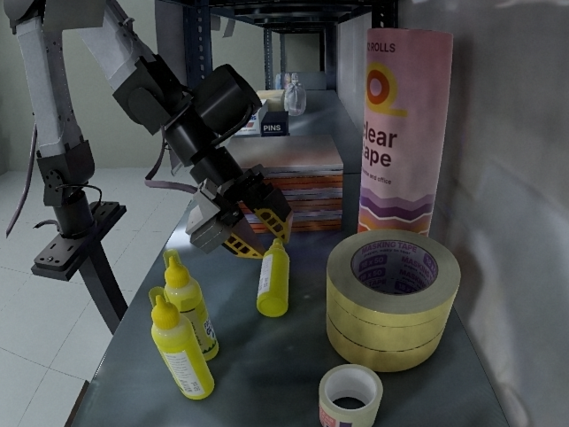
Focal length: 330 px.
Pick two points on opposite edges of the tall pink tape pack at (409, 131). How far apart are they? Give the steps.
Real size ≈ 8.9 cm
Edges: (363, 130), (445, 133)
Size in pixels = √((445 - 363)² + (133 - 130)²) = 82 px
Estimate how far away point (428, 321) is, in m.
0.228
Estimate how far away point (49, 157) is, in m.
0.350
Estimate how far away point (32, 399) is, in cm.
71.8
